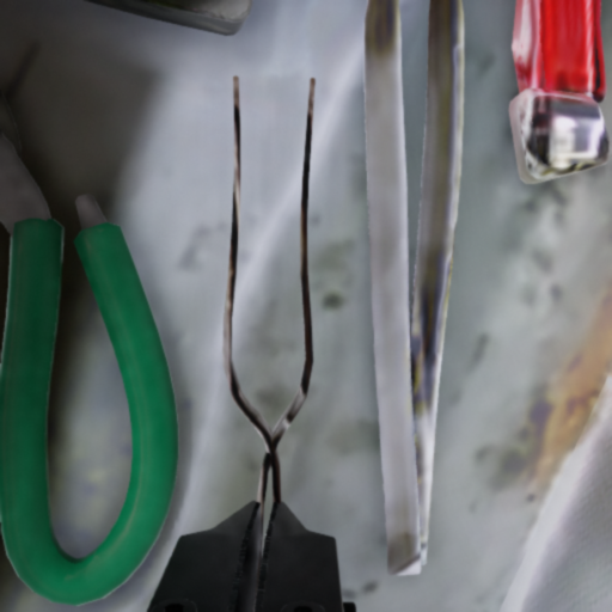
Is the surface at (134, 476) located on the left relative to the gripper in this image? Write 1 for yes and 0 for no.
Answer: 1
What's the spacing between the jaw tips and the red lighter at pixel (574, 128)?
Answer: about 125 millimetres
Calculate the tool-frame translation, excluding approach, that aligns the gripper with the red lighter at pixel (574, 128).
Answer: right by 79 millimetres / up by 95 millimetres
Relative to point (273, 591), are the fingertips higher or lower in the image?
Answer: higher
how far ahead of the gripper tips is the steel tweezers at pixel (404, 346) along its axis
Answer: about 17 millimetres
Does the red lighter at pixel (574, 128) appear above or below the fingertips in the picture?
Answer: above
